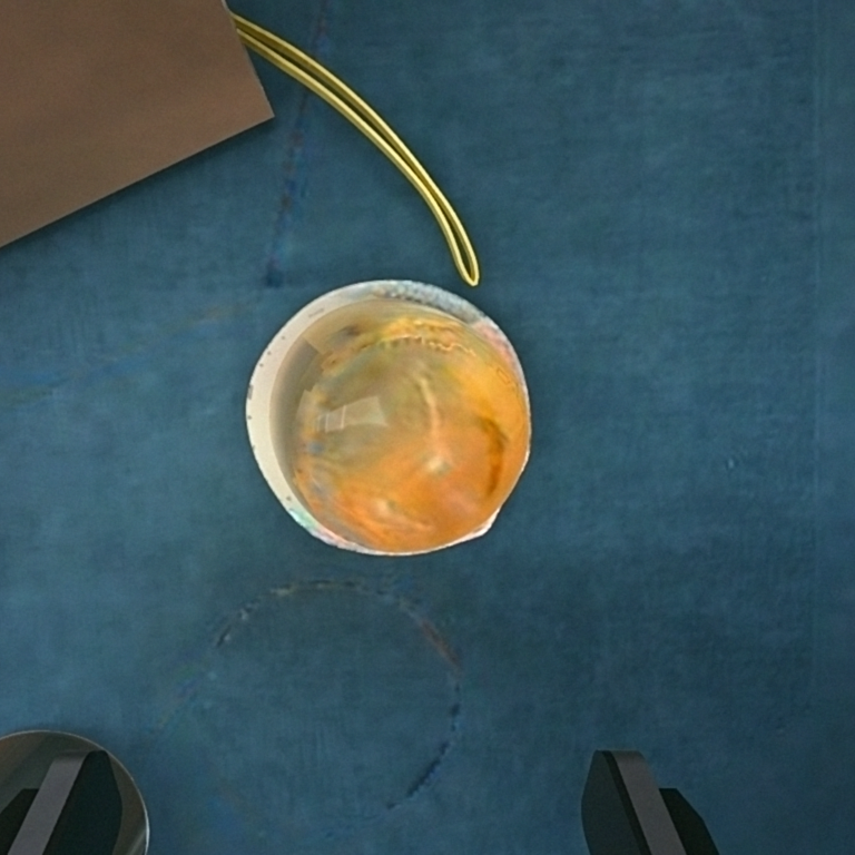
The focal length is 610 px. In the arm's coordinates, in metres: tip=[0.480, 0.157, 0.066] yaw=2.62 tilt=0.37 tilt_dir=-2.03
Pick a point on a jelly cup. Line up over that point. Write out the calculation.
Jelly cup: pixel (391, 467)
Where the gripper would land: (367, 558)
Error right in the picture ~ 0.008 m
Error up in the picture ~ 0.047 m
Picture right, in the arm's axes = (cos(yaw), sin(yaw)) = (cos(2.62), sin(2.62)) = (-0.867, 0.498)
Picture up, in the arm's axes = (-sin(yaw), cos(yaw)) = (-0.498, -0.867)
Move = error right * picture right + error up * picture up = 0.008 * (-0.867, 0.498) + 0.047 * (-0.498, -0.867) = (-0.030, -0.037) m
Target = tip + move = (0.480, 0.157) + (-0.030, -0.037) = (0.450, 0.120) m
Distance to move = sqrt((-0.030)**2 + (-0.037)**2) = 0.048 m
Already lined up (within 0.02 m)? 0.048 >= 0.02, so no
